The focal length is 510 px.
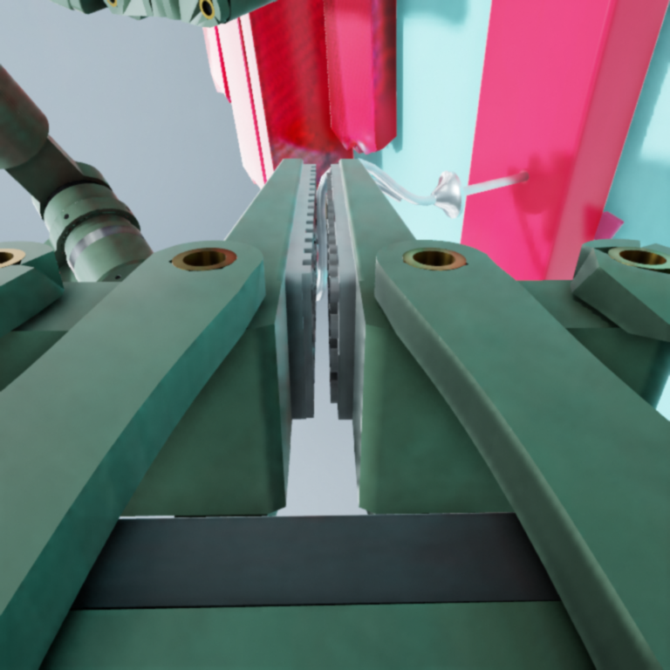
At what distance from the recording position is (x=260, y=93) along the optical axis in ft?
0.73

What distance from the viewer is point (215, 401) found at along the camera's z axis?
4.9 centimetres

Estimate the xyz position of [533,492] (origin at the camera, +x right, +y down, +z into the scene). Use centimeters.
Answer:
(1.0, 0.8, 2.5)

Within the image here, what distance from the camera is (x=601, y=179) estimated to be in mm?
134

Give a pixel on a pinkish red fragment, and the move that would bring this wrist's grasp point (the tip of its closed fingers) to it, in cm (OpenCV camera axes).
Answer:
(607, 220), offset (7.9, -0.2, 1.9)

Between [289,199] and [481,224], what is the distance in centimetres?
9.9

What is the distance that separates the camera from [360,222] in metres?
0.07

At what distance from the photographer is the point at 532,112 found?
5.23 inches

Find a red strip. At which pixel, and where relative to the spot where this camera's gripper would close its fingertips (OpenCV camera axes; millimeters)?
(352,21), offset (10, -97, 84)

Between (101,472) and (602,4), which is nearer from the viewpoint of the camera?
(101,472)

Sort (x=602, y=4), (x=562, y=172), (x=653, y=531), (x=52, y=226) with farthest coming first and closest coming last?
(x=52, y=226) → (x=562, y=172) → (x=602, y=4) → (x=653, y=531)

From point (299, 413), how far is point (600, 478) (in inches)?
1.91

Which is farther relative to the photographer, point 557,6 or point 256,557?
point 557,6

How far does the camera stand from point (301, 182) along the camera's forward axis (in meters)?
0.10

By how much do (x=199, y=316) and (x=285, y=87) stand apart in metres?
0.22

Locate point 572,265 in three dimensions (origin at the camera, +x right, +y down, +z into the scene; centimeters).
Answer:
(7.0, -2.1, 15.0)

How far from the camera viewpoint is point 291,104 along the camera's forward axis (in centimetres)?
22.9

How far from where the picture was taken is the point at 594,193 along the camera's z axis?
136mm

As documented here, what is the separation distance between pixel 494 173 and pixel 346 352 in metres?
0.11
